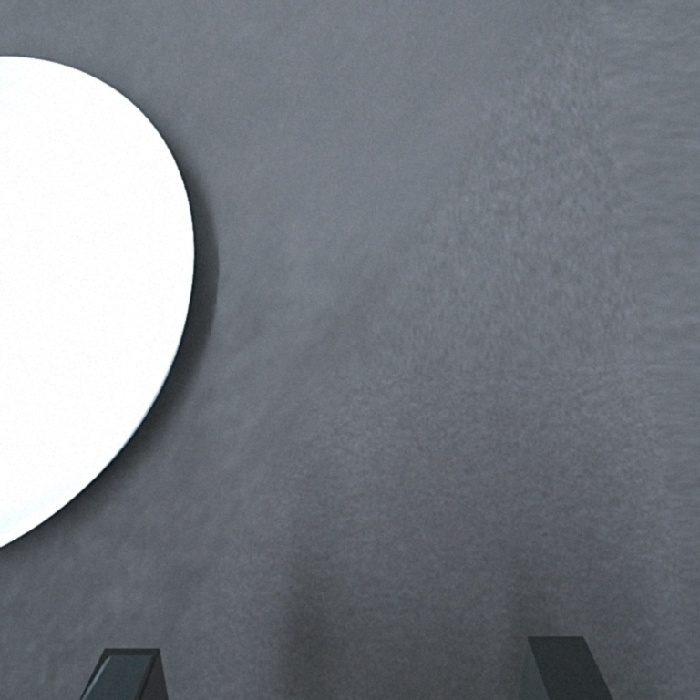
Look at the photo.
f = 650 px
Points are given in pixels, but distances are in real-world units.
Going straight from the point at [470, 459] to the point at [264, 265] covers 0.100 m.
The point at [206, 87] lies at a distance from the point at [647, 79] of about 0.168 m.
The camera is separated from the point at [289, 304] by 0.229 m.
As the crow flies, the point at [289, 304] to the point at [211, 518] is 0.077 m.
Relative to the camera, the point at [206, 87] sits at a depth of 0.262 m.
